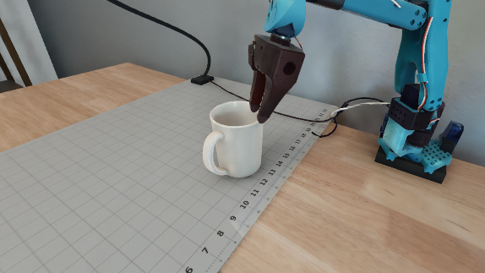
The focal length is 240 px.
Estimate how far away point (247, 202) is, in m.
0.333
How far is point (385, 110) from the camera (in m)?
0.555
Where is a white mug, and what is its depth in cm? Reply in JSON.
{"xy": [235, 128], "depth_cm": 31.7}
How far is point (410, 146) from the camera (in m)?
0.383
